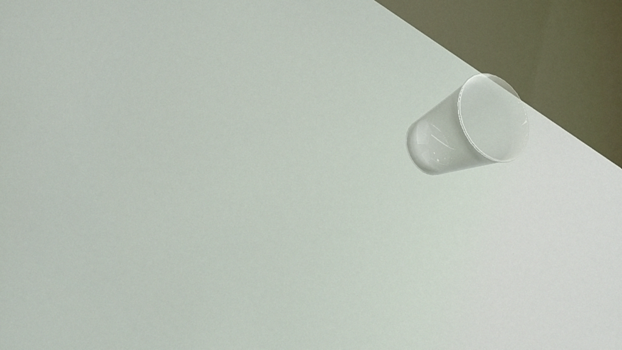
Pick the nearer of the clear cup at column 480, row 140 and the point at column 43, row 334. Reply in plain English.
The point at column 43, row 334, I think.
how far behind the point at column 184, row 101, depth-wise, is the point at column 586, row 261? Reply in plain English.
Roughly 23.2 centimetres.
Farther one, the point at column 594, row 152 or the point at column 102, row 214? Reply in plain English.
the point at column 594, row 152
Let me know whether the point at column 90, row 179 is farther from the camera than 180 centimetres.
No
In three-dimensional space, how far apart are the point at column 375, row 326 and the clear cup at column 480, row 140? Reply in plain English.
Close to 23.8 centimetres.
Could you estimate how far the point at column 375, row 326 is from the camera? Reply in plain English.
Its depth is about 89.1 centimetres.
